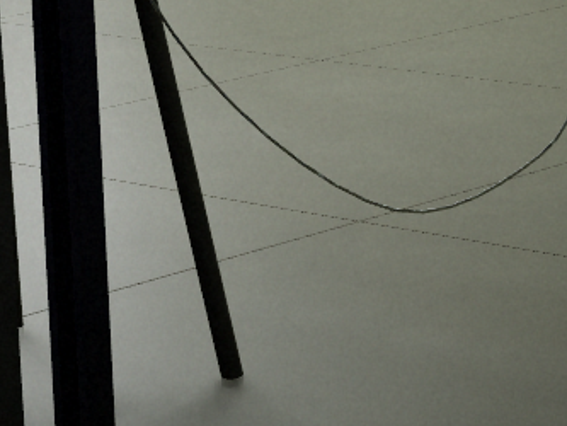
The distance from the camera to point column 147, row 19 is 2.67 metres.
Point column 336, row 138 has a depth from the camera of 3.87 metres.
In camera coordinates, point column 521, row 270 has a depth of 3.12 metres.
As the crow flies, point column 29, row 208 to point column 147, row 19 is 0.89 metres.
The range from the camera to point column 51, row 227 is 2.04 metres.
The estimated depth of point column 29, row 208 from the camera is 3.52 metres.
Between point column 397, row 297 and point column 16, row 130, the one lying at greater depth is point column 16, row 130.
